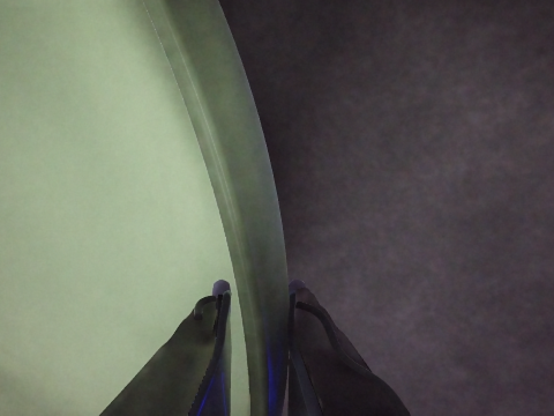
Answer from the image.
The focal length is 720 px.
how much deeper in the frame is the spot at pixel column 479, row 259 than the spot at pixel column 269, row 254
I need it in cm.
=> 7.2 cm
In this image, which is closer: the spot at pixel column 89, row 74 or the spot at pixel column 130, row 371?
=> the spot at pixel column 89, row 74
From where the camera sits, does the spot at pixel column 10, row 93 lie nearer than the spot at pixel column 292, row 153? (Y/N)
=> Y
